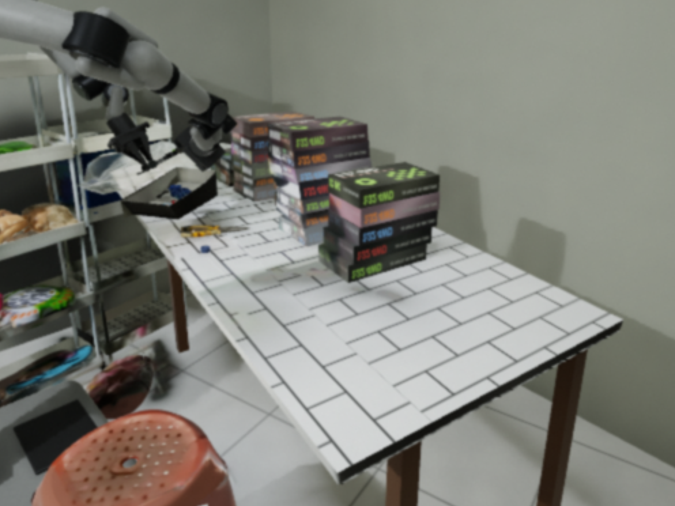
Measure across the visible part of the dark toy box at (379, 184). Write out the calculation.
True span ≈ 23.9 cm
Edges: (330, 193), (439, 175)
Span in pixels = √((439 − 330)² + (193 − 175)²) = 110 px
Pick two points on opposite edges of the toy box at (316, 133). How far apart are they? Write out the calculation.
True span ≈ 24.5 cm
Edges: (268, 138), (367, 128)
Span in pixels = √((367 − 268)² + (138 − 128)²) = 100 px
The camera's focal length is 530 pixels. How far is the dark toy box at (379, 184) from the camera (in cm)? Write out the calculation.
Depth = focal length × true span ÷ span in pixels = 530 × 23.9 ÷ 110 = 115.2 cm
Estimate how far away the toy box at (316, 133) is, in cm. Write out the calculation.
Depth = focal length × true span ÷ span in pixels = 530 × 24.5 ÷ 100 = 129.8 cm
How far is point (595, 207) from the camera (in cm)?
152.3
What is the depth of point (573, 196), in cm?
156.2
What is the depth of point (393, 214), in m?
1.121
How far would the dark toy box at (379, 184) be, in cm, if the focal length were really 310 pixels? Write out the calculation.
Depth = focal length × true span ÷ span in pixels = 310 × 23.9 ÷ 110 = 67.4 cm
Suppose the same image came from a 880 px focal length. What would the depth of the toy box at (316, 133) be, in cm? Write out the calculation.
Depth = focal length × true span ÷ span in pixels = 880 × 24.5 ÷ 100 = 215.6 cm
